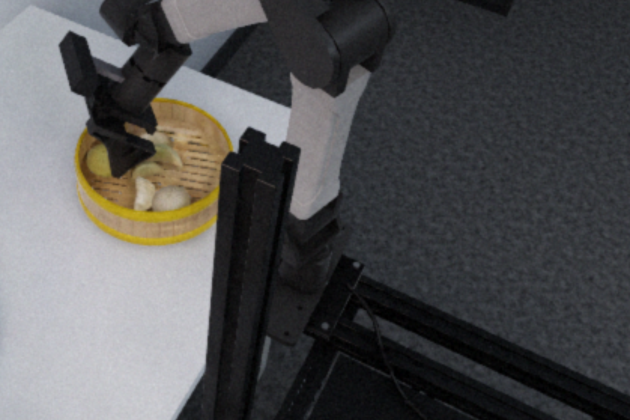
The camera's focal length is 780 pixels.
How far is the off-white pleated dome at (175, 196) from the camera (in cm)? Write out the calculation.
Real size ≈ 4.9 cm
Edge pixels: (151, 200), (189, 195)
Size in pixels = √((189 − 151)² + (200 − 195)²) = 38 px
Depth = focal length × real size / size in pixels = 780 × 4.9 / 38 = 100.6 cm
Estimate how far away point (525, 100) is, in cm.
237.2
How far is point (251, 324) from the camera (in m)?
0.469
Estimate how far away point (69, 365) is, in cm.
93.0
